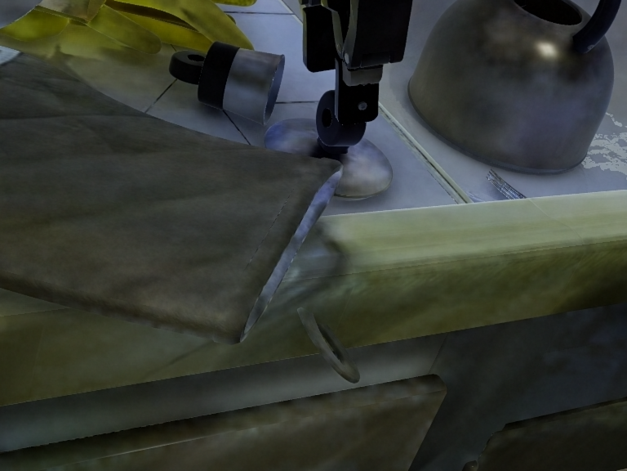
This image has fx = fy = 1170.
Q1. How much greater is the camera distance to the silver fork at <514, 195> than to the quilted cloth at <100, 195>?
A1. 0.547 meters

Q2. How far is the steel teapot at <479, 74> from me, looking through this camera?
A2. 1.067 meters

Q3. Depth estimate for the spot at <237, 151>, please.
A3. 0.579 meters

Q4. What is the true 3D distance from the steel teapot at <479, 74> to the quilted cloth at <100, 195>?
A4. 0.622 meters

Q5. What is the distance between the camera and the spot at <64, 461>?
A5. 0.548 meters

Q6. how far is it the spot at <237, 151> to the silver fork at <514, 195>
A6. 0.527 meters

